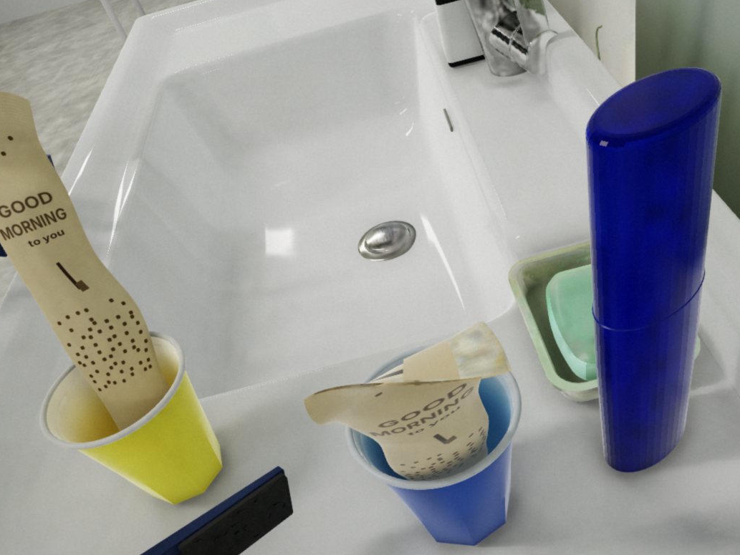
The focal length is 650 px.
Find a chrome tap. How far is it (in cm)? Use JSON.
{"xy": [495, 24], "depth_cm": 57.3}
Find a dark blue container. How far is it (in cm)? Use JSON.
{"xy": [641, 153], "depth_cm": 19.6}
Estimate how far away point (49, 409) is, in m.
0.328
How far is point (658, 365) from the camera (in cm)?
26.7
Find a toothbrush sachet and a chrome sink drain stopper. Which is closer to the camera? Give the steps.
Toothbrush sachet: at (16, 170), depth: about 30.2 cm
Chrome sink drain stopper: at (393, 239), depth: about 70.3 cm
Depths: 30.2 < 70.3
Closer: toothbrush sachet
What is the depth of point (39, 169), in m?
0.306
